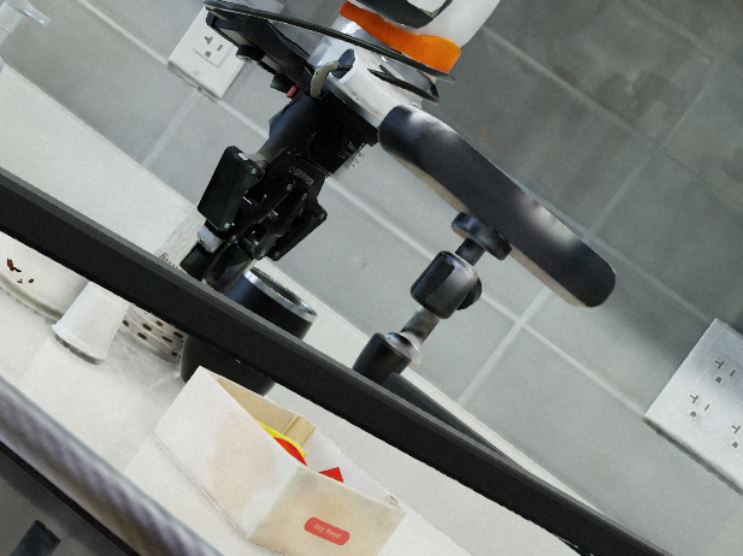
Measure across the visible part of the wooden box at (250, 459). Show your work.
Real span ≈ 18.5 cm
Endpoints: (172, 402), (378, 553)
Apparent span = √((378 − 172)² + (553 − 402)²) = 255 px
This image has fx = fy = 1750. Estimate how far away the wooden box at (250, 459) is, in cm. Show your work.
Depth = focal length × real span ÷ apparent span = 1750 × 18.5 ÷ 255 = 127.0 cm
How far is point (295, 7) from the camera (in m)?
1.757
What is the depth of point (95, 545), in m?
1.155
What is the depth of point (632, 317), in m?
1.664
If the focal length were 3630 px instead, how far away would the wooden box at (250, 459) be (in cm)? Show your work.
Depth = focal length × real span ÷ apparent span = 3630 × 18.5 ÷ 255 = 263.4 cm
